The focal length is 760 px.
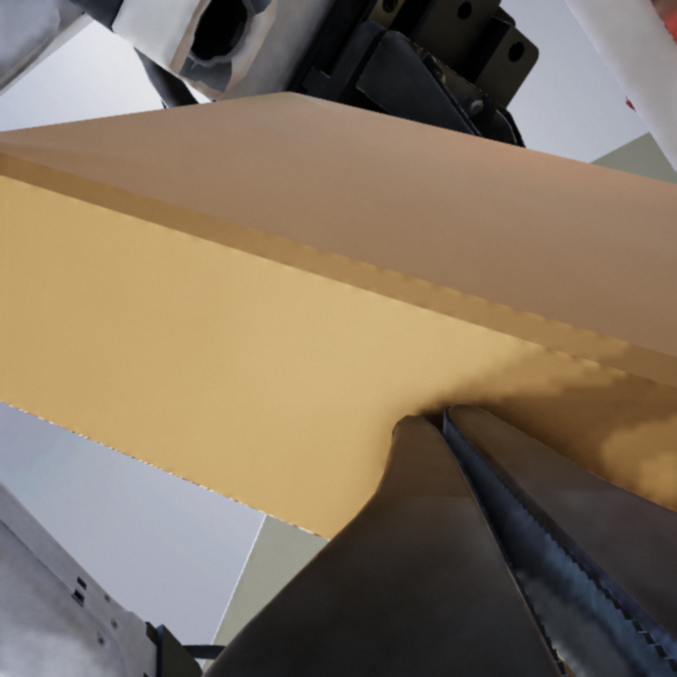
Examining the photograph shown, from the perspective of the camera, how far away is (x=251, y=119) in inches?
6.61

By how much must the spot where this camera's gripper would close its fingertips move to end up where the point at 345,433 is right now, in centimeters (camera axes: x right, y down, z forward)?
(-1.2, -0.2, 0.4)

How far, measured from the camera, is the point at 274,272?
9.8 cm

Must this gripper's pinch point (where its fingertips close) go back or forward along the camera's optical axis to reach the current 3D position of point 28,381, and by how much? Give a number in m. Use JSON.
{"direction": "forward", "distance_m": 0.024}

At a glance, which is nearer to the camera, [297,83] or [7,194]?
[7,194]

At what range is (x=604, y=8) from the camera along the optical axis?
0.467 meters

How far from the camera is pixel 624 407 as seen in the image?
0.087 meters

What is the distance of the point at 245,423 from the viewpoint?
10.8 centimetres

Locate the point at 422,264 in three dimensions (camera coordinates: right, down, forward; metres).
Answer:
(0.011, -0.010, 0.099)

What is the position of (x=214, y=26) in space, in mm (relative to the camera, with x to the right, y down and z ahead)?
(-33, -82, 200)

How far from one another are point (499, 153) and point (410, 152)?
2.9 cm

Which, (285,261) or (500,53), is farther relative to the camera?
(500,53)

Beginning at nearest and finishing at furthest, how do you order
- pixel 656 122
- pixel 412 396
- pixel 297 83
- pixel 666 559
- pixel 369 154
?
pixel 666 559, pixel 412 396, pixel 369 154, pixel 297 83, pixel 656 122

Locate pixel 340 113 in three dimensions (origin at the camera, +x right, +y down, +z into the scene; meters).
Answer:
(0.000, -0.057, 0.194)

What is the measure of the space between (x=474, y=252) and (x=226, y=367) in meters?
0.039

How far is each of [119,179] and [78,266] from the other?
14 mm

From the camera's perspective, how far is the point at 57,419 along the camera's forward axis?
0.124 m

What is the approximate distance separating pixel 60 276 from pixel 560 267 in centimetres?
7.3

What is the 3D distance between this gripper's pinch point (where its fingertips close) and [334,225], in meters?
0.034

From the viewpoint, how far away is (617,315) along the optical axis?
0.308 ft

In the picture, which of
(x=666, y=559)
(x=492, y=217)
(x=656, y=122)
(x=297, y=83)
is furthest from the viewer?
(x=656, y=122)

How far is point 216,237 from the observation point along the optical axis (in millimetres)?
101

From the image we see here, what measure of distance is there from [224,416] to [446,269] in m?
0.038

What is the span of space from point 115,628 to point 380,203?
13.98 inches

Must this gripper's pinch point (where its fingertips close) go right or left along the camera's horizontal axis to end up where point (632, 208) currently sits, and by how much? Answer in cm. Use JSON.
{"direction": "right", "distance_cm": 4.6}

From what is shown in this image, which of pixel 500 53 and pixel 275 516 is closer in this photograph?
pixel 275 516

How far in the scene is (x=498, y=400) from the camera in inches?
3.64
